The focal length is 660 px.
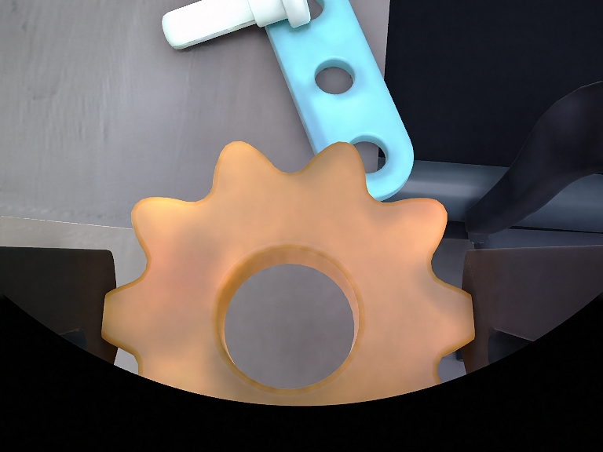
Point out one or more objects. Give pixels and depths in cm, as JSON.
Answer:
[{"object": "orange gear", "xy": [390, 308], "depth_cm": 9.1}]

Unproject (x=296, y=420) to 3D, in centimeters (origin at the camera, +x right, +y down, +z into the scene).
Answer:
(0.0, 0.5, 1.8)

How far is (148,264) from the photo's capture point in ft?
0.304

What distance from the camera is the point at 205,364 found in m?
0.088

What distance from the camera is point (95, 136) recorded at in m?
0.258

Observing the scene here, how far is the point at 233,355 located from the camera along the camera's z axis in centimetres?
23.1

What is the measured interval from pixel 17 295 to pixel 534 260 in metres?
0.052

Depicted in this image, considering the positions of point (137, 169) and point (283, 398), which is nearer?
point (283, 398)

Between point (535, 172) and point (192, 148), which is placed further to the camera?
point (535, 172)

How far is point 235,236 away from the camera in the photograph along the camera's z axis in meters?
0.094

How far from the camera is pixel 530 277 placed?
6.9cm

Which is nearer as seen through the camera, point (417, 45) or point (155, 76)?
point (155, 76)

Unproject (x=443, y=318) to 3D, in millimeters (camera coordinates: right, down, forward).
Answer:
(19, 13, 90)

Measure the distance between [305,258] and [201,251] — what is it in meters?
0.016

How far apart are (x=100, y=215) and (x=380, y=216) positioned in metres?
0.176

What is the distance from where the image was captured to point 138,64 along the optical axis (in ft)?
0.878

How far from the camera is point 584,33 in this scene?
22.08 inches
